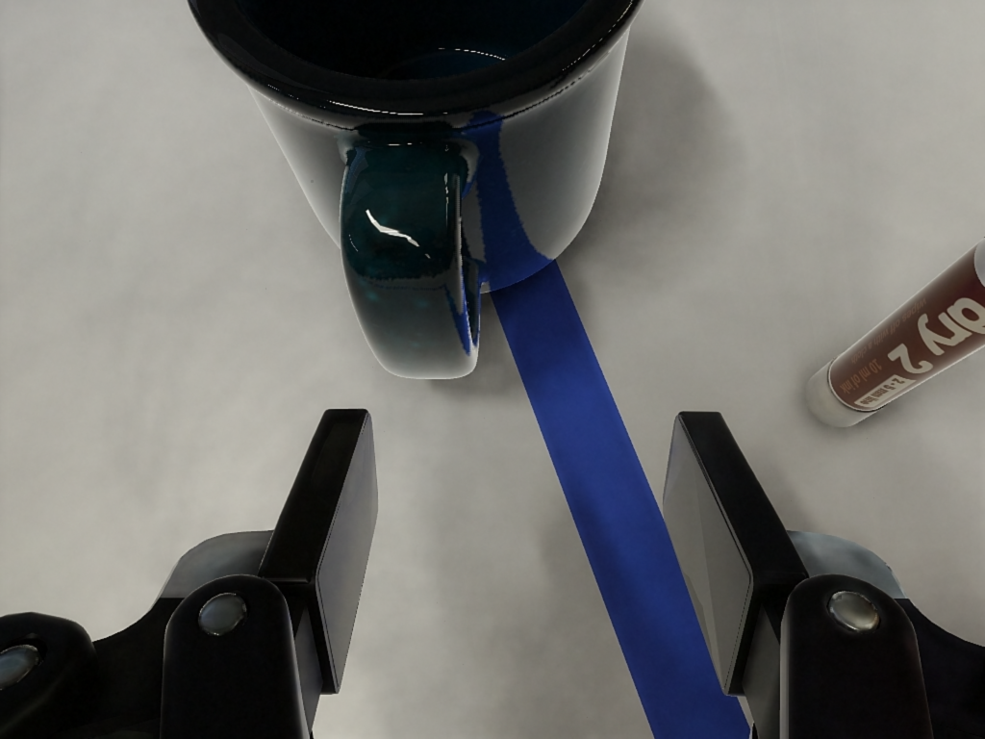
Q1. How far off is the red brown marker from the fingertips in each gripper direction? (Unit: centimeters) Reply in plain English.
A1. 8.7 cm to the right, 1.0 cm up and 2.8 cm forward in the hand's frame.

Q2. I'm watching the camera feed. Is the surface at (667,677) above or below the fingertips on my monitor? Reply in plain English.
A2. In the photo, the surface at (667,677) is below the fingertips.

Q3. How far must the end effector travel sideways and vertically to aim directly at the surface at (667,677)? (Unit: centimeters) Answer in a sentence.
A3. 4.1 cm to the right and 8.9 cm down should do it.

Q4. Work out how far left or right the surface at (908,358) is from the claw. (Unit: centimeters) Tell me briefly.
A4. Estimate: 8.8 cm to the right.

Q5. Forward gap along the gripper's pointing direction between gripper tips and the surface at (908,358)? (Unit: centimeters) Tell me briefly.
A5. Approx. 3.9 cm.

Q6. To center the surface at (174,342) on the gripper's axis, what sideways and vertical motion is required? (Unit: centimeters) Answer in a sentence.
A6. To center the surface at (174,342) on the tool axis, the gripper moves 10.5 cm to the left and 3.0 cm down.

